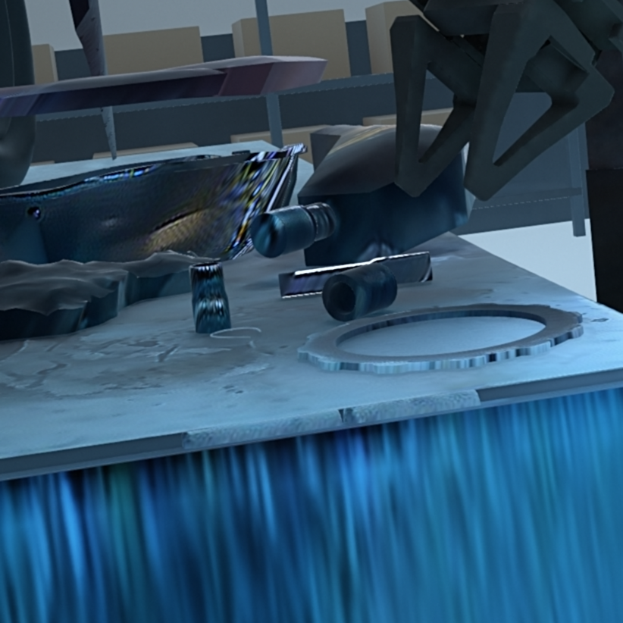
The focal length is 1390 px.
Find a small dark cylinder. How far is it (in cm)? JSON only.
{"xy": [369, 281], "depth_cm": 66.8}
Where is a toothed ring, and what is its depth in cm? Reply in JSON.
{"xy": [314, 351], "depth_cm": 58.8}
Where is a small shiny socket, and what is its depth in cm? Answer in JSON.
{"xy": [202, 286], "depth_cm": 67.2}
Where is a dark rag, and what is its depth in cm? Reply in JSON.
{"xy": [48, 306], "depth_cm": 72.1}
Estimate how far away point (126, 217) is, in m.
0.878
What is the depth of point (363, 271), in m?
0.672
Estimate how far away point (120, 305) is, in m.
0.771
